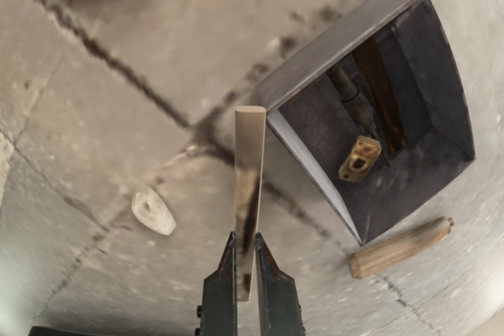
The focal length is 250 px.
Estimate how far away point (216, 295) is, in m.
0.08
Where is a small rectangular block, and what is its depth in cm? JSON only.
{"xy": [359, 167], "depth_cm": 17.5}
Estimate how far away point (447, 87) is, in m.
0.12
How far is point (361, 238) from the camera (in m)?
0.16
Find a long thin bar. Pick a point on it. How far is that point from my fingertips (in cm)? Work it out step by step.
Where the fingertips would meet: at (244, 232), depth ≈ 12.2 cm
Long thin bar: at (245, 224), depth ≈ 11.1 cm
Forward = object depth - fingertip depth = 11.1 - 12.2 = -1.1 cm
Right of the fingertips ≈ 0.0 cm
Down from the fingertips ≈ -0.8 cm
Distance = sqrt(forward^2 + right^2 + down^2) = sqrt((-1.1)^2 + 0.0^2 + (-0.8)^2) = 1.4 cm
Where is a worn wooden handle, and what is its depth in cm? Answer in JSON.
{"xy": [374, 262], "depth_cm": 22.4}
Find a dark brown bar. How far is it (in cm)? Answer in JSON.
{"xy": [396, 136], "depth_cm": 16.8}
